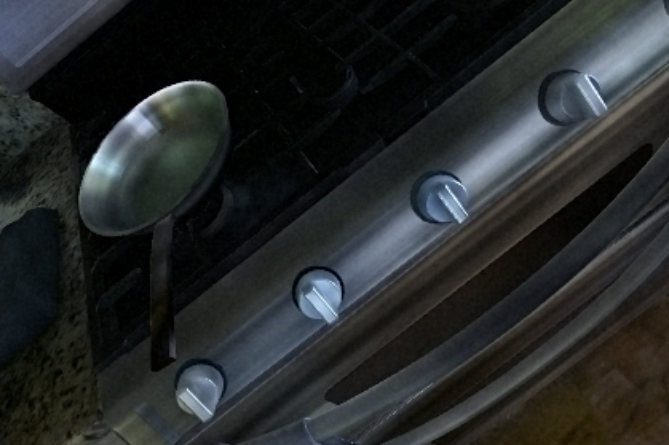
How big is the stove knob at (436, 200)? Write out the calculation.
Actual size ≈ 4.3 cm
Endpoints: (417, 200), (467, 200)
Apparent size = 467 − 417 = 50 px
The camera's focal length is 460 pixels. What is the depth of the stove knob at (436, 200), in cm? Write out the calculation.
Distance = focal length × actual size / apparent size = 460 × 4.3 / 50 = 39.6 cm
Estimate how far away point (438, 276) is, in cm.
48.1
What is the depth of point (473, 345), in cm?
41.3
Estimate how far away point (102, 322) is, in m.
0.498
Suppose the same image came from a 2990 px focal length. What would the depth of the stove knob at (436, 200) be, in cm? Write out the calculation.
Distance = focal length × actual size / apparent size = 2990 × 4.3 / 50 = 257.1 cm
